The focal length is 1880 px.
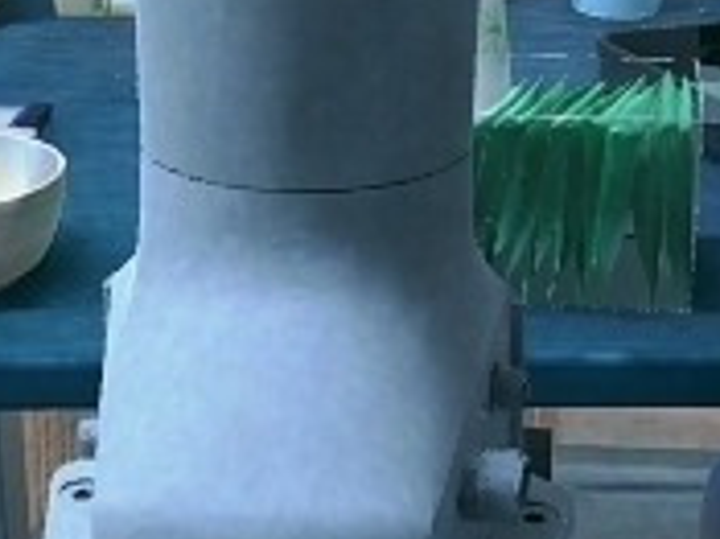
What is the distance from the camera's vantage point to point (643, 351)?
812 mm

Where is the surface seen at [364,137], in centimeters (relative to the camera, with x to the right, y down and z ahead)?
(0.1, -4.0, 56.9)

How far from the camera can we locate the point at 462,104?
0.595 m

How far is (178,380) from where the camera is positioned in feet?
1.865

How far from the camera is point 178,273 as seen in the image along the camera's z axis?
58.9cm

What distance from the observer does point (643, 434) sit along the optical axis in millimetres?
2199

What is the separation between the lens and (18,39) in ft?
4.244

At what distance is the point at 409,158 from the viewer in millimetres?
580

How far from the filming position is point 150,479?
1.813 ft

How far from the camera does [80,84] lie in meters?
1.190
